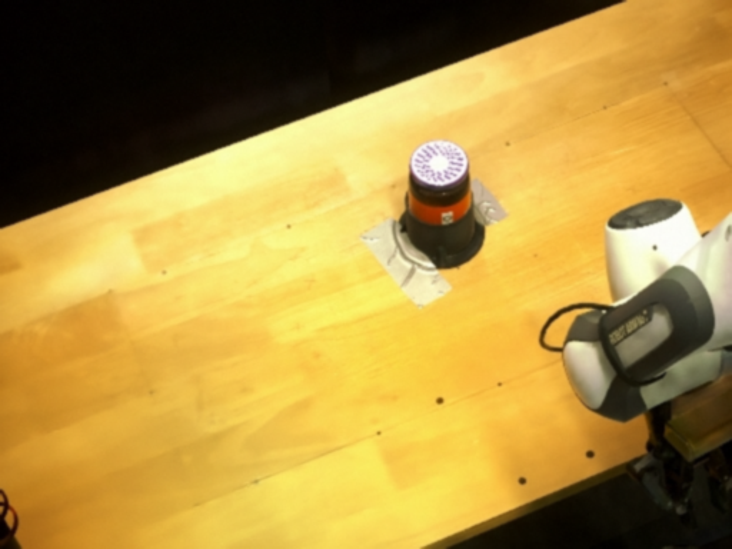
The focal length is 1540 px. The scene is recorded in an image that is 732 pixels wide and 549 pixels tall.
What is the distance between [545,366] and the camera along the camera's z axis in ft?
5.65

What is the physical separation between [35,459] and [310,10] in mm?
754

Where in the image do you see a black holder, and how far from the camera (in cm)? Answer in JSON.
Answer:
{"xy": [449, 240], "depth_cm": 177.9}

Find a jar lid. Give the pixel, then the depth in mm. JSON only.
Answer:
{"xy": [436, 159], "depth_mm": 1723}

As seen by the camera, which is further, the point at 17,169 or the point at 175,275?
the point at 17,169

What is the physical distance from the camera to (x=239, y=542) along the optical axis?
1620mm

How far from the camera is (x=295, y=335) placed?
1760 millimetres

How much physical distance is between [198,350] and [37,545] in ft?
0.93

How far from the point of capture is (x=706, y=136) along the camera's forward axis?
6.206 ft

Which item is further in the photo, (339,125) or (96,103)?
(96,103)

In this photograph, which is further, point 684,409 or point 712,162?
point 712,162

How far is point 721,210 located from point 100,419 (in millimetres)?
766

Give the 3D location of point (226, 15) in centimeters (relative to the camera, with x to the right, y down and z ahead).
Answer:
(-18.8, -35.0, 207.0)

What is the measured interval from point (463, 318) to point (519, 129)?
0.940 ft

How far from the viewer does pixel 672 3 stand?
2.02 metres

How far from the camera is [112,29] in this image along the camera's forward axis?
2.05 meters

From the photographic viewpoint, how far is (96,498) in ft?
5.44

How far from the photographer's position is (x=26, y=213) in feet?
7.53

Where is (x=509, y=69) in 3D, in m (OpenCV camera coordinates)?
(0.184, -0.263, 1.968)
